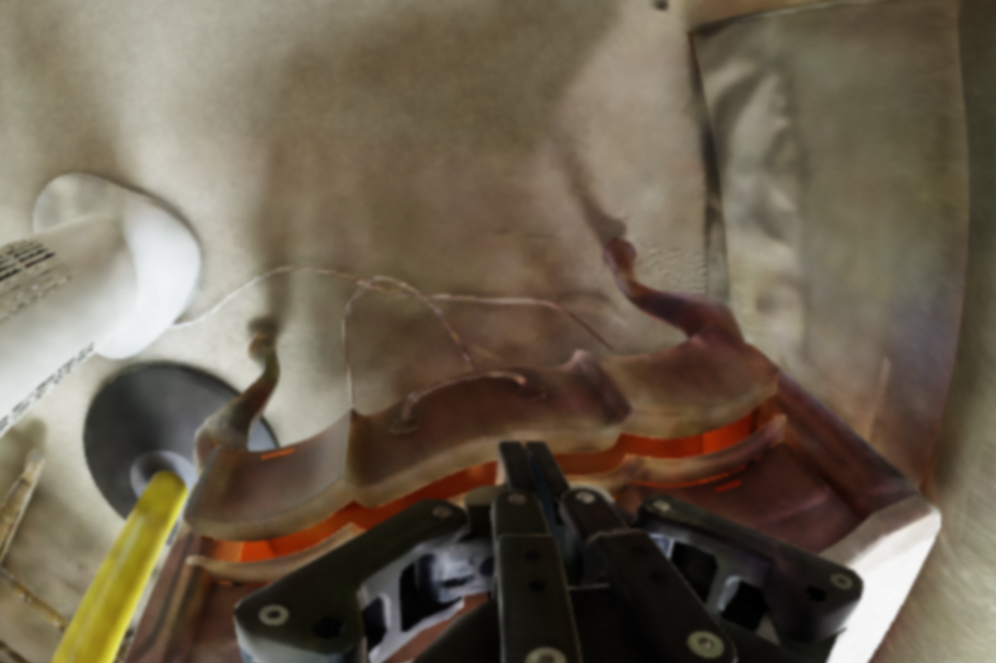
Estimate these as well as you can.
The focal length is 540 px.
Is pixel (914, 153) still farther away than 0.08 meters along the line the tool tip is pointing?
Yep.

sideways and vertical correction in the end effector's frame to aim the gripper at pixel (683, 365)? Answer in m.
Right: 0.165 meters, down: 0.016 meters.

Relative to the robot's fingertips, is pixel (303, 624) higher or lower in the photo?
Lower.

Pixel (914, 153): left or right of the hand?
Right.

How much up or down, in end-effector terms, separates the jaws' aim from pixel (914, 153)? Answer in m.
Up: 0.179 meters.

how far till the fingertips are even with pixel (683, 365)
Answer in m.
Around 0.209 meters.

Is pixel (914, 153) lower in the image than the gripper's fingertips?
Nope.

